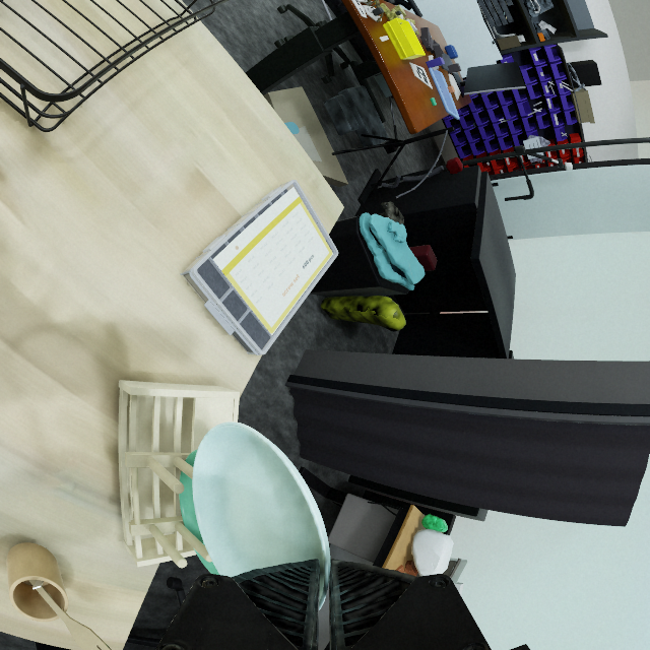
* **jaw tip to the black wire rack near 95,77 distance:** 345 mm
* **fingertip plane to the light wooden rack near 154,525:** 113 mm
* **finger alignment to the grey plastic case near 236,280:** left: 94 mm and up: 171 mm
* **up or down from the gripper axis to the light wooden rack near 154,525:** down
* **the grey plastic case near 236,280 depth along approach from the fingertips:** 200 mm
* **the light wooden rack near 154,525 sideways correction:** left: 156 mm
